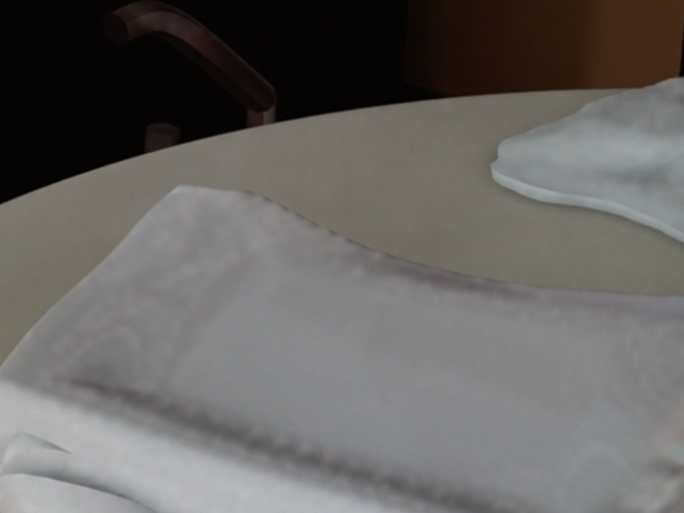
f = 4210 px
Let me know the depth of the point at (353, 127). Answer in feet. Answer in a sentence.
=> Its depth is about 5.3 ft.
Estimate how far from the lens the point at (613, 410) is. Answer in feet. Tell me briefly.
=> Roughly 4.0 ft from the viewpoint.
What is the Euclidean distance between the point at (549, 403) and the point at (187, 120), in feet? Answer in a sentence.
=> The distance is about 4.4 ft.
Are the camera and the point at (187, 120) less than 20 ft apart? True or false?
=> true
